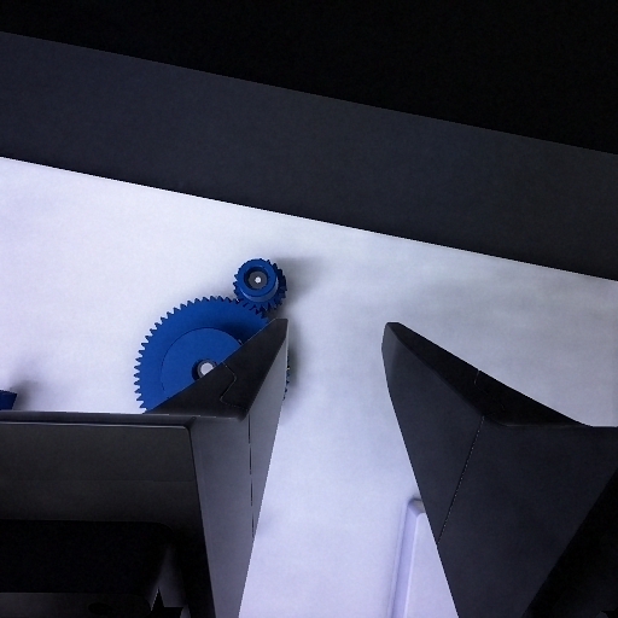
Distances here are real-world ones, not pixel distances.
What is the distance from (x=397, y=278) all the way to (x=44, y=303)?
6.22 inches

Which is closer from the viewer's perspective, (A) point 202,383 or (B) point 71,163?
(A) point 202,383

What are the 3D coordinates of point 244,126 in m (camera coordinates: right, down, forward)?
(-0.033, -0.094, 0.181)

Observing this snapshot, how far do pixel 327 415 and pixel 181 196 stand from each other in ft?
0.397

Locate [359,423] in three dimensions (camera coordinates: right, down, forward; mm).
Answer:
(21, 48, 150)

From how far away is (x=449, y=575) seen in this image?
0.233ft

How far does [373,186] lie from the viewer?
0.581ft

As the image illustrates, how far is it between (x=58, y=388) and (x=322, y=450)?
0.115 metres

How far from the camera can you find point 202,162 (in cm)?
17.7

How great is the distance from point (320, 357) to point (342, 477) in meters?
0.050

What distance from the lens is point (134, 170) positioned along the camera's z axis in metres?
0.175

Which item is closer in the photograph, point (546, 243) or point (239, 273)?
point (239, 273)

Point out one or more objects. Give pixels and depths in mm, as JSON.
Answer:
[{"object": "blue gear", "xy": [263, 296], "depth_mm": 139}]

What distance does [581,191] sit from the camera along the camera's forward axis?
180mm

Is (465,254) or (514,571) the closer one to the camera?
(514,571)

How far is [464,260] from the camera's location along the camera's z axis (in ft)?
0.538

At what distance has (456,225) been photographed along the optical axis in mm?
175

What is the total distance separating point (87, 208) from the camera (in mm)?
164
